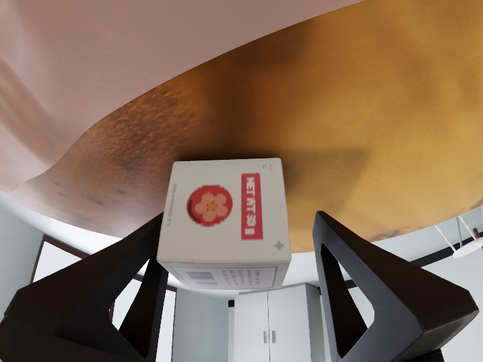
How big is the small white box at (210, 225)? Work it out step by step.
True size ≈ 4.4 cm
Edge pixels: (161, 227), (288, 222)
Apparent size = √((288 − 161)² + (227 − 222)²) = 127 px
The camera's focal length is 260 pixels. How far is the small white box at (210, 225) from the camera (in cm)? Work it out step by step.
Depth = focal length × true size / apparent size = 260 × 4.4 / 127 = 9.0 cm
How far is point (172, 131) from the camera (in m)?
0.094
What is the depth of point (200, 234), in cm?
8.4
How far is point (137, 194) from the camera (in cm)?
12.7
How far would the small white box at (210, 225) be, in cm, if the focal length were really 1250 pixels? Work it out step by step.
Depth = focal length × true size / apparent size = 1250 × 4.4 / 127 = 43.3 cm
